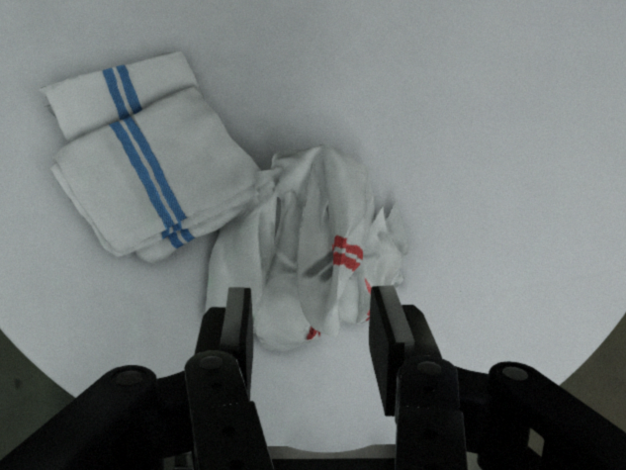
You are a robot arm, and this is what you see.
Find the depth of the white towel at pixel (327, 226).
=> roughly 25.5 inches
Which is further into the scene, the point at (351, 192) or the point at (129, 459)?
=> the point at (351, 192)
How far away does the point at (198, 90) sit from the point where this was shot?
=> roughly 26.6 inches
